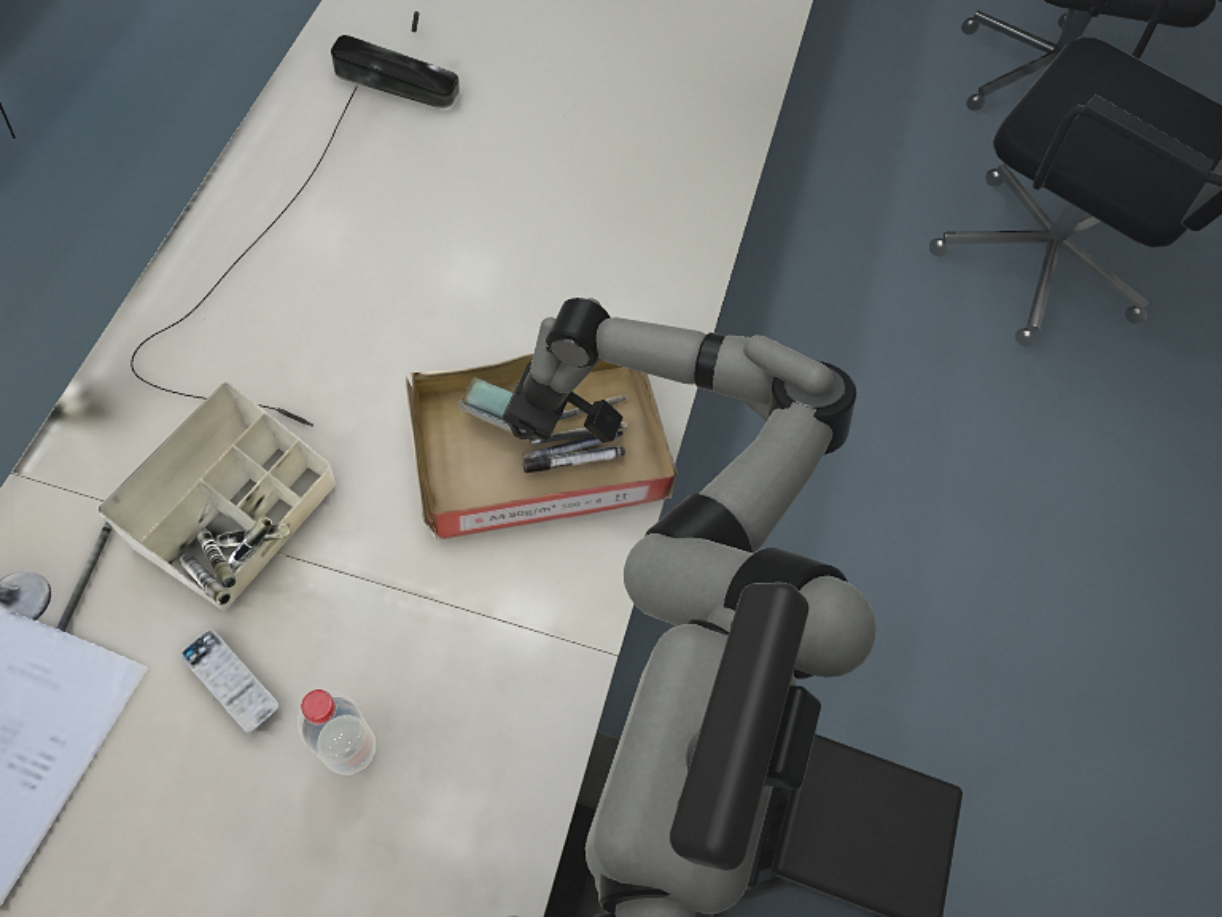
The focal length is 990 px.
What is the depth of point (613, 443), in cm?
141.4
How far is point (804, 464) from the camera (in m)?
0.979
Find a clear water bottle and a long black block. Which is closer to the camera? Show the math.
Clear water bottle: at (346, 729), depth ≈ 103.3 cm
Long black block: at (385, 77), depth ≈ 165.4 cm
Comparison: 103.3 < 165.4
Closer to the camera: clear water bottle
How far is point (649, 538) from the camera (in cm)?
91.0
